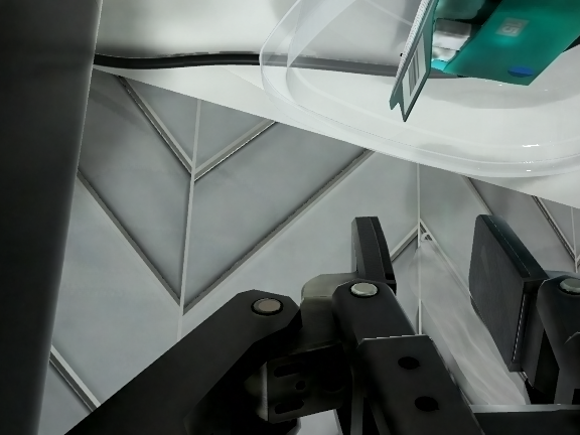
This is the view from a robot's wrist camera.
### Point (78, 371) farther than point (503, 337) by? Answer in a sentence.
My estimate is 145 mm.

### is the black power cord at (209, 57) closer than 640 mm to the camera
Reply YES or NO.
YES

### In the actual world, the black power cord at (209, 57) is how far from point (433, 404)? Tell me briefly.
About 241 mm apart.

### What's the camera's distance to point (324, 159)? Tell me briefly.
Around 383 mm.

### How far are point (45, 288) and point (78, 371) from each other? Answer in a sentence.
They're about 136 mm apart.

